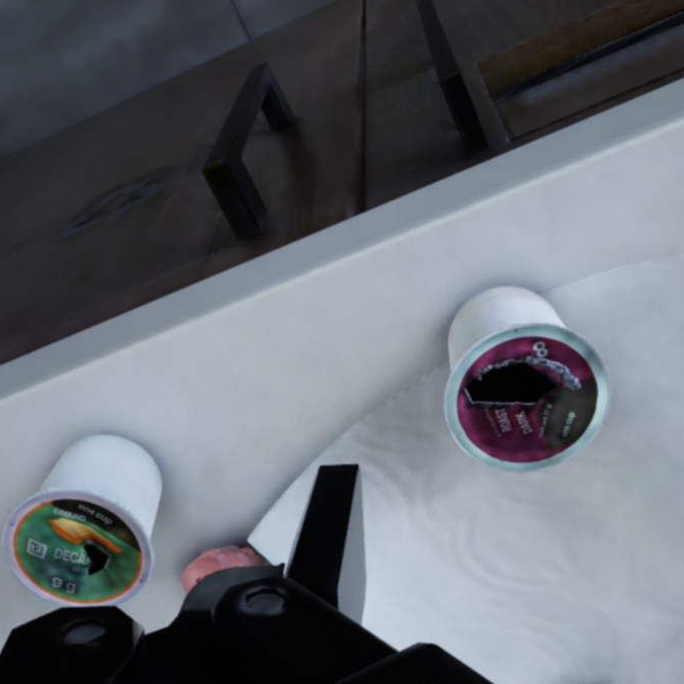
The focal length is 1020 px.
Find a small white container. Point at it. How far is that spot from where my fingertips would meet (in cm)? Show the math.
Where the fingertips would meet: at (630, 487), depth ≈ 16.5 cm
Small white container: at (105, 559), depth ≈ 34.6 cm
Ahead = object depth − fingertip depth = 34.6 − 16.5 = 18.1 cm
Right of the fingertips ≈ -13.0 cm
Down from the fingertips ≈ 4.1 cm
Distance = √(ahead² + right² + down²) = √(18.1² + (-13.0)² + 4.1²) = 22.7 cm
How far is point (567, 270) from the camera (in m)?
0.336
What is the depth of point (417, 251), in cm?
33.3
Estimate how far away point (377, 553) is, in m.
0.382
